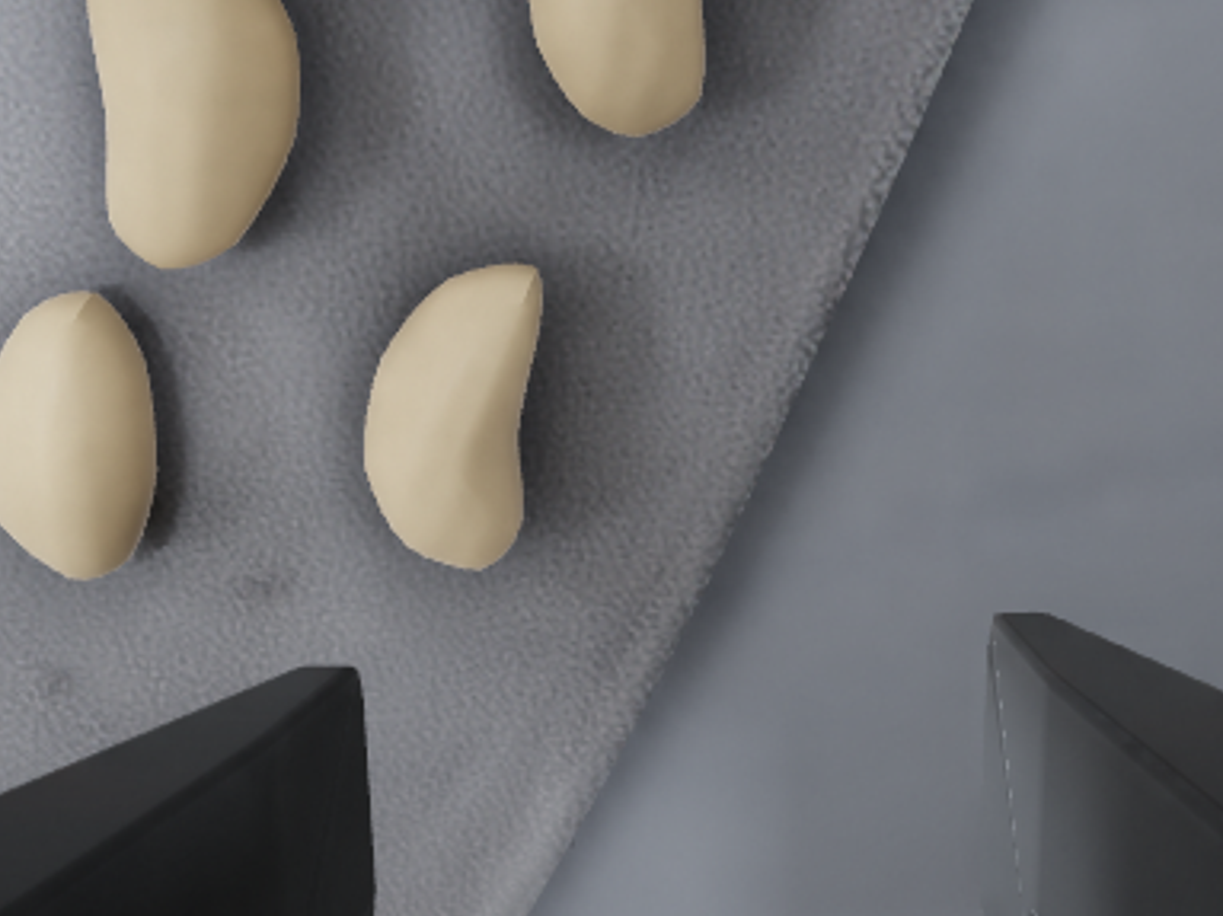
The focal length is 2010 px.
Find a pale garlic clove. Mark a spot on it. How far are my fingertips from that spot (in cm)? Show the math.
Where the fingertips would meet: pixel (673, 772), depth: about 9.2 cm
Pale garlic clove: pixel (186, 75), depth: about 17.9 cm
Ahead = object depth - fingertip depth = 17.9 - 9.2 = 8.7 cm
Right of the fingertips: about -4.7 cm
Down from the fingertips: about -3.7 cm
Total distance = sqrt(ahead^2 + right^2 + down^2) = sqrt(8.7^2 + (-4.7)^2 + (-3.7)^2) = 10.6 cm
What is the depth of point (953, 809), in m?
0.223
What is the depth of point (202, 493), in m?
0.208
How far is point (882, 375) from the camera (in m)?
0.209
